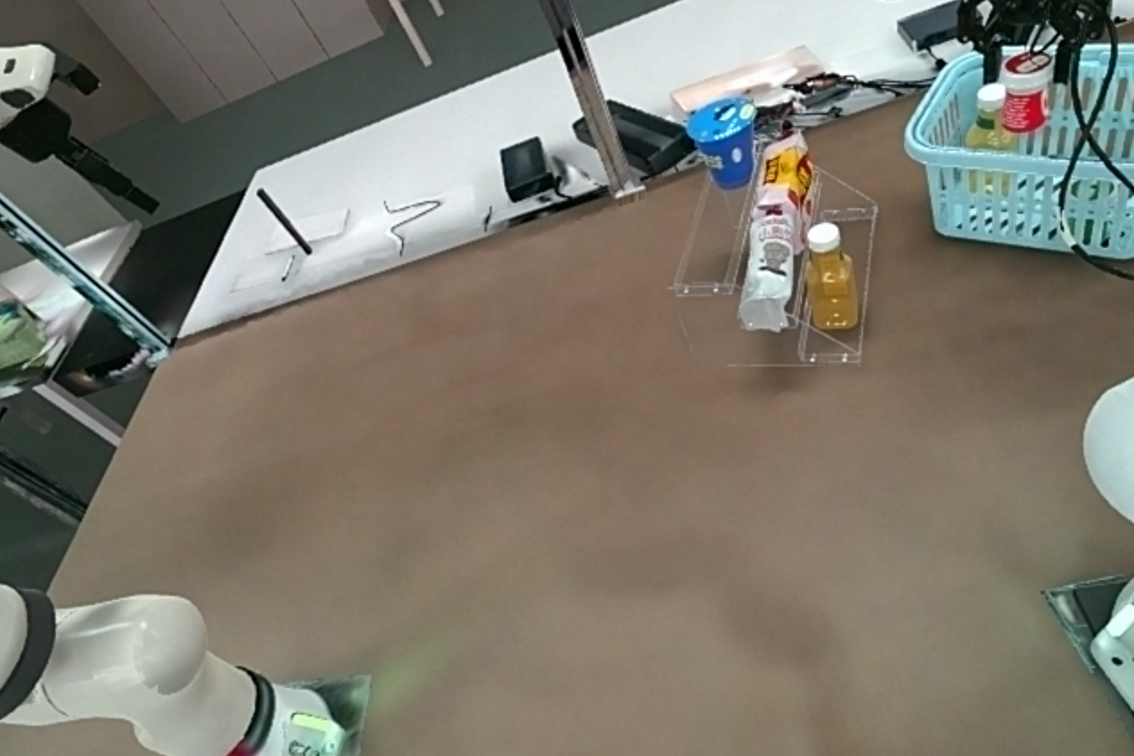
I'm wondering whether the blue cup at (729, 139) is less wide than 120 millimetres. Reply YES or NO.
Answer: YES
How much distance lies between the juice bottle at (826, 275) and the power supply at (526, 178), point to point?
Answer: 795 millimetres
Estimate the distance from the camera to the power supply at (526, 178).
Answer: 1602 millimetres
